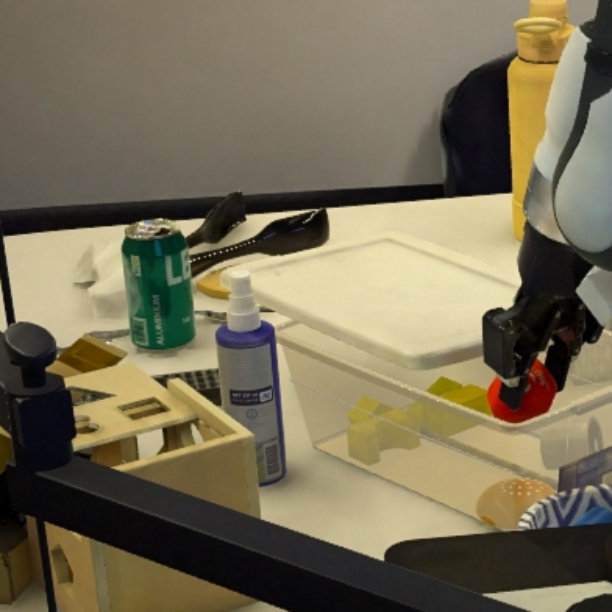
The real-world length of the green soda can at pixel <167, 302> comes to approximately 0.13 m.
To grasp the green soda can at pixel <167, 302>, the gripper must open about 0.06 m.
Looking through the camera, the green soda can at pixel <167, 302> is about 2.38 m away.
